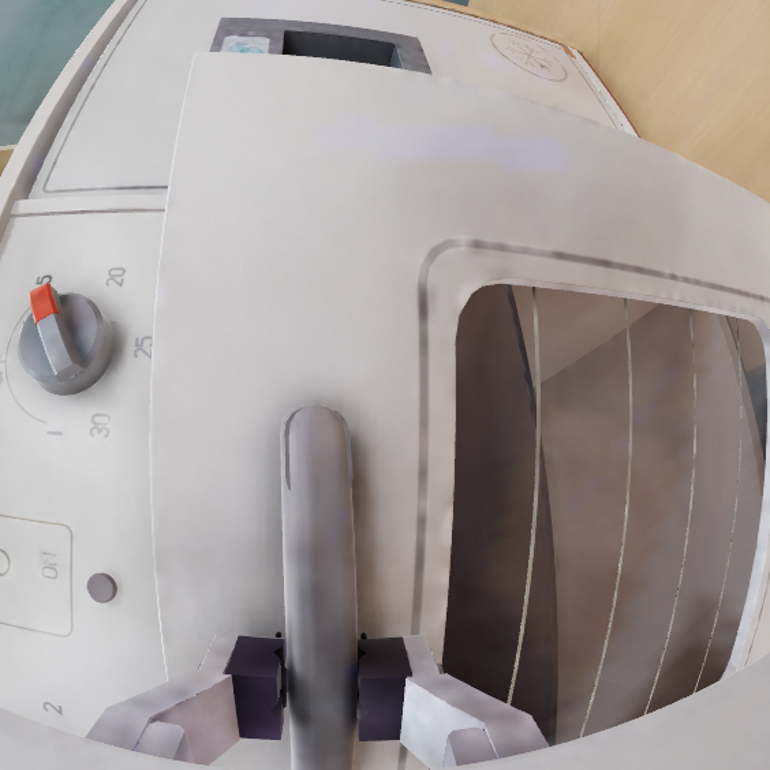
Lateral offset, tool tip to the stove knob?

9.1 cm to the left

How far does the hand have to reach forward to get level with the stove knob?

5.3 cm

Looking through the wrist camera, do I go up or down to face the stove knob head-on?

up

